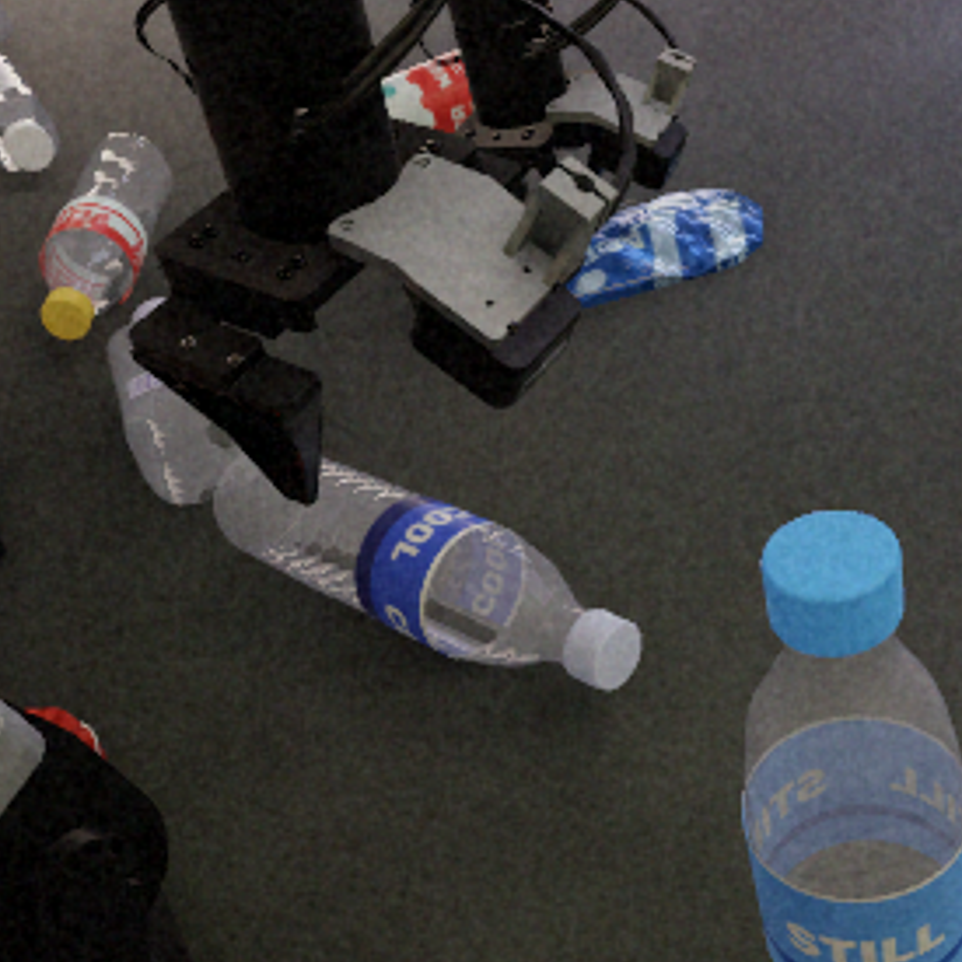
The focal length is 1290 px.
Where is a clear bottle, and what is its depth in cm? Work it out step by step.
Pixel: (369, 543)
Edges: (398, 629), (457, 511)
Size in the image = sqrt((457 - 398)^2 + (629 - 511)^2) = 132 px
Real size ≈ 5.8 cm
Depth = focal length * real size / size in the image = 1290 * 5.8 / 132 = 56.7 cm
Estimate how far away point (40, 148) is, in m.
1.099
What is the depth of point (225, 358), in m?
0.419
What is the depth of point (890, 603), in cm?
27.3
